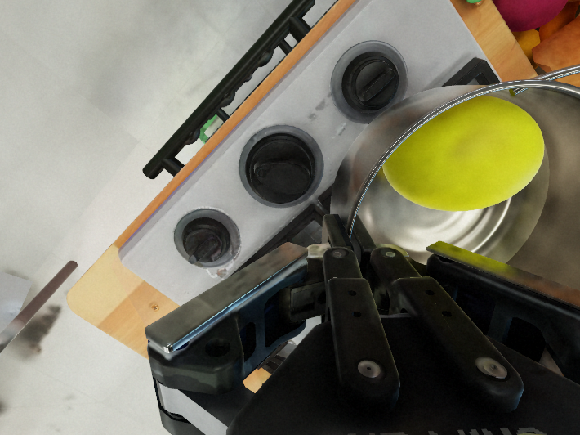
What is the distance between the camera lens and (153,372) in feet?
0.275

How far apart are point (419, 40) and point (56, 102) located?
0.817 m

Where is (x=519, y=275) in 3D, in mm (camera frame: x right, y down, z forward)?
(69, 17, 107)

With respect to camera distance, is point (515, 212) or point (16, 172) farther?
point (16, 172)

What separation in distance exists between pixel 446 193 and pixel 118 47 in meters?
0.794

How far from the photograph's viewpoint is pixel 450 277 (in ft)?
0.384

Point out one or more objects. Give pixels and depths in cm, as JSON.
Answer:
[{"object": "stove knob", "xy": [278, 159], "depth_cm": 23.0}, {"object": "black handle", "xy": [208, 107], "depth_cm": 29.9}]

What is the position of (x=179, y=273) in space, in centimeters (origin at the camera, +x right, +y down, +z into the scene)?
(-8.9, 4.5, 28.1)

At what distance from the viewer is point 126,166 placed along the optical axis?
83.0 centimetres

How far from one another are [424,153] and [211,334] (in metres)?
0.114

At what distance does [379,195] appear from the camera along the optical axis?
20.7 cm

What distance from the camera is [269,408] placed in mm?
72

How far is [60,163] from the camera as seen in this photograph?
32.16 inches

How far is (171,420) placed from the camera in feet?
0.286

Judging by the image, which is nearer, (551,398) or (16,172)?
(551,398)

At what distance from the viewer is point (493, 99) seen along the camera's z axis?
0.497 ft

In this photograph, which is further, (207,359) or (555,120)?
(555,120)

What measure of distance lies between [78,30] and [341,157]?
29.13 inches
